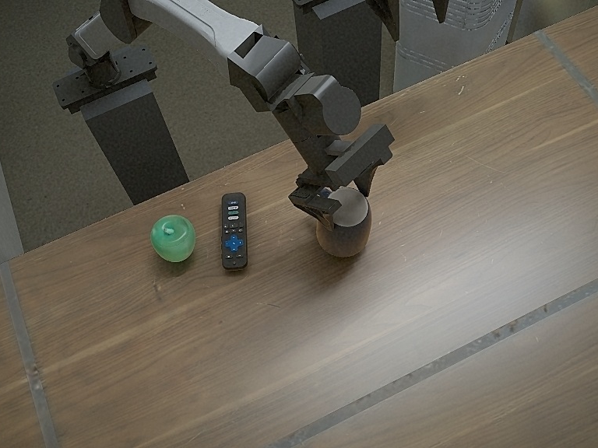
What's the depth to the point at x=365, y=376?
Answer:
38.6 inches
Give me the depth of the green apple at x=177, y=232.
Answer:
41.0 inches
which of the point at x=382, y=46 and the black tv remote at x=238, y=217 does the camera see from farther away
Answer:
the point at x=382, y=46
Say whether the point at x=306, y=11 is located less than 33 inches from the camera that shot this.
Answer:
nope
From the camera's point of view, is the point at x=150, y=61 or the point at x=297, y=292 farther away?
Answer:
the point at x=150, y=61
